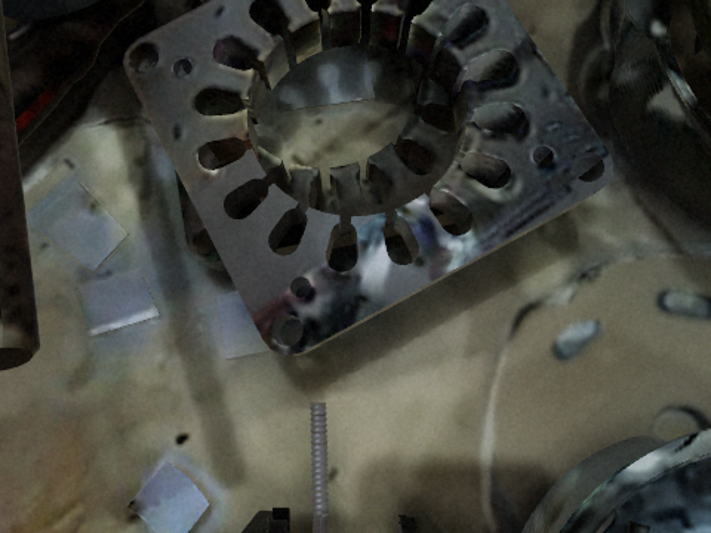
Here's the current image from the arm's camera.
**What is the direct line distance between the spot at <594, 213> and the pale square scrap seen at <156, 504>?**
120 mm

**How far is the grey bolt seen at <320, 436> from me, looking through this camera?**
116 mm

**What is the direct line distance between the spot at <708, 286> and the grey bolt seen at <320, 436>?**
92 mm

**Depth reading at the pale square scrap seen at <156, 504>?**
116 mm

**is the square stator plate seen at <224, 36> further away than 180 mm from cam
Reply YES or NO.**
NO

**What depth does the camera see the spot at <708, 286> at?**
126 mm

**Estimate depth: the spot at <95, 141>.**
131 mm

